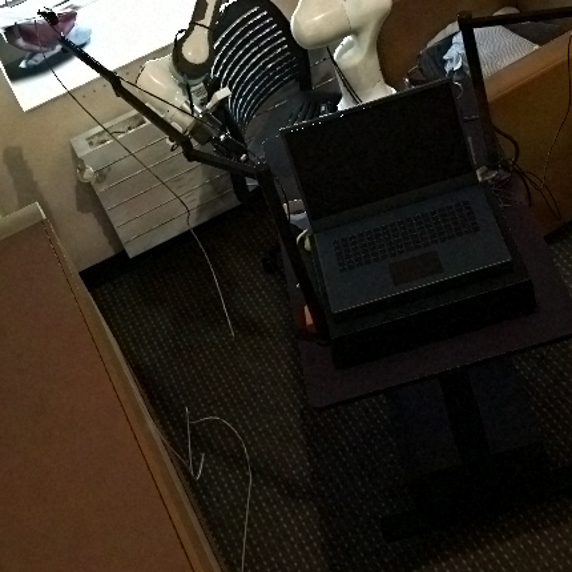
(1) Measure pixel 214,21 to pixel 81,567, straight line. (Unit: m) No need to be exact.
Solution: 1.3 meters
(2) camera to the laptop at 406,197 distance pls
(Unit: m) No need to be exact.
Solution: 2.6 meters
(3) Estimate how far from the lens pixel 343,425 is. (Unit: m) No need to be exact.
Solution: 3.3 meters
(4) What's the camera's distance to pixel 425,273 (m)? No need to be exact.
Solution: 2.4 meters
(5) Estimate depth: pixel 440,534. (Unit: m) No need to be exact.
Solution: 2.9 meters
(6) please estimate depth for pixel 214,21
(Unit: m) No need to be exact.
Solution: 2.7 meters
